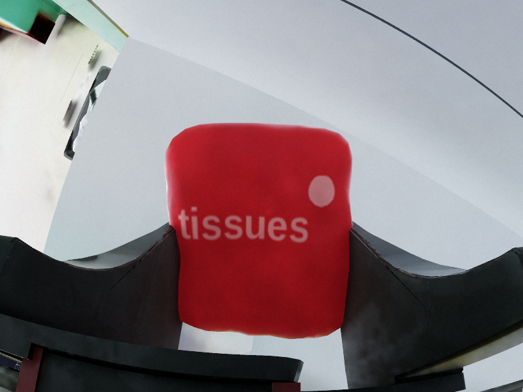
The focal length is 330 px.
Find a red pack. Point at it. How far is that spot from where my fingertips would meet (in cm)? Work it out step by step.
Where the fingertips would meet: at (262, 206), depth ≈ 14.5 cm
Red pack: at (248, 278), depth ≈ 11.7 cm
Ahead = object depth - fingertip depth = 11.7 - 14.5 = -2.8 cm
Right of the fingertips ≈ -0.6 cm
Down from the fingertips ≈ 2.5 cm
Distance = √(ahead² + right² + down²) = √((-2.8)² + (-0.6)² + 2.5²) = 3.8 cm
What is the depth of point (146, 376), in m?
0.03
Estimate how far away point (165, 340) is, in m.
0.10
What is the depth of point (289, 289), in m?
0.12
